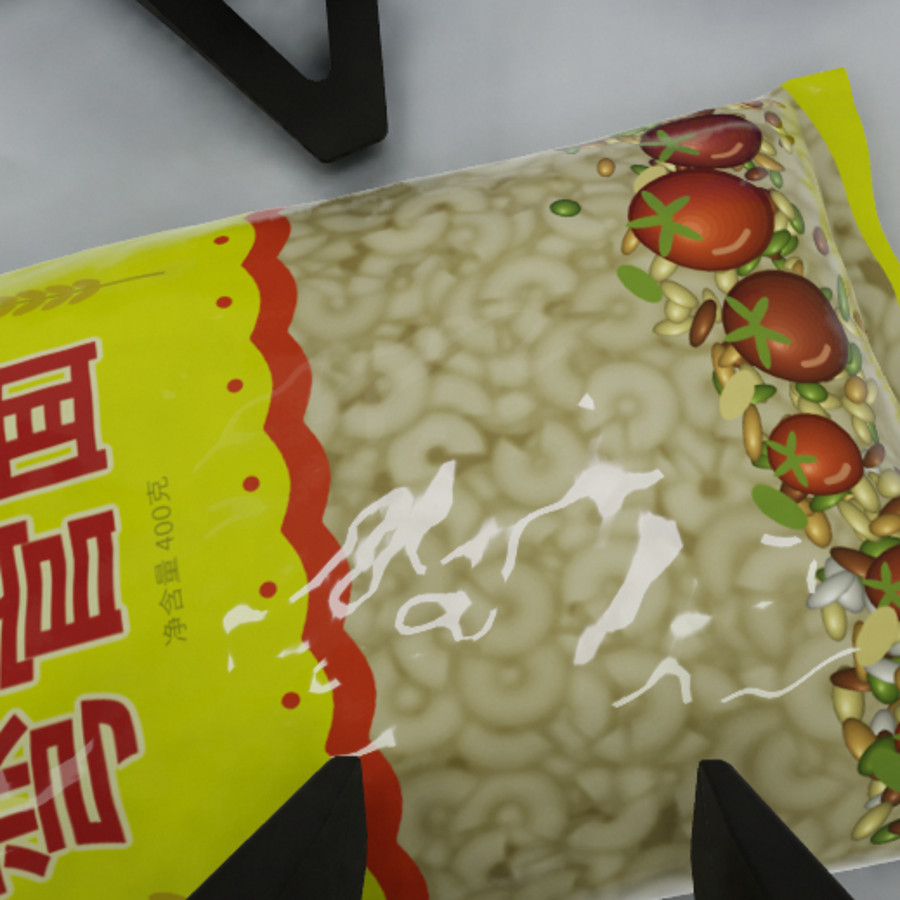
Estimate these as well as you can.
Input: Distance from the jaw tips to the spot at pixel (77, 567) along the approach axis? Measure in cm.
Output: 3.7
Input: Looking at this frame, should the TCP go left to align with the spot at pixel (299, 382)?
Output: yes
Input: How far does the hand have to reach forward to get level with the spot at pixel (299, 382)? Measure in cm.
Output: 5.3
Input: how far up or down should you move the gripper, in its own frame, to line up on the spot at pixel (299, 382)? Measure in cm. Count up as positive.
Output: 3.0
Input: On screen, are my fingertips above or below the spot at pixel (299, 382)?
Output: below
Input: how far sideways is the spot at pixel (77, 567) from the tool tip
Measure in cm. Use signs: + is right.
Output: -6.5
